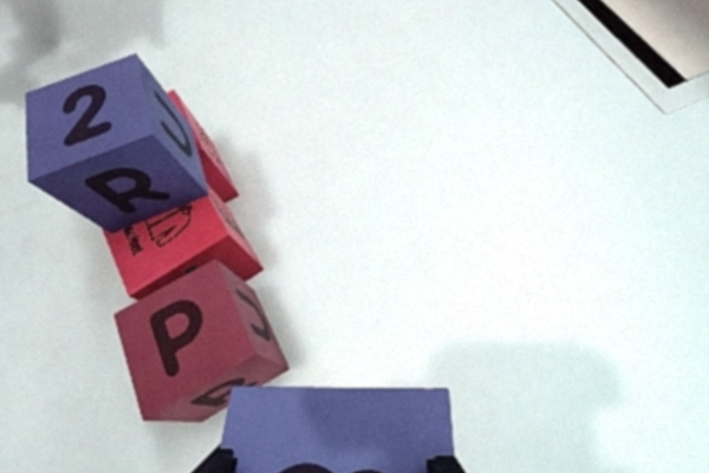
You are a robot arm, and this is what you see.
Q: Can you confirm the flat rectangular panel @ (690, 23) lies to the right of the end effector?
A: Yes.
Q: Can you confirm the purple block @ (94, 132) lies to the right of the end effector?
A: No.
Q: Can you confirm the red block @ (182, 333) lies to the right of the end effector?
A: No.
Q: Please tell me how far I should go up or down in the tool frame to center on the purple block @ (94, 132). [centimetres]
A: Up by 6.2 centimetres.
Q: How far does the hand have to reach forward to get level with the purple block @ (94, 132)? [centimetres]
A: 9.2 centimetres.
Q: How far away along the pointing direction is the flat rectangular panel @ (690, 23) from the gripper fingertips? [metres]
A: 0.247 metres.
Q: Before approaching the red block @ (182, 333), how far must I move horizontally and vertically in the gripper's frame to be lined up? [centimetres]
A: Left by 7.5 centimetres and down by 2.0 centimetres.
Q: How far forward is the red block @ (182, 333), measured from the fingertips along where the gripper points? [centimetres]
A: 7.8 centimetres.
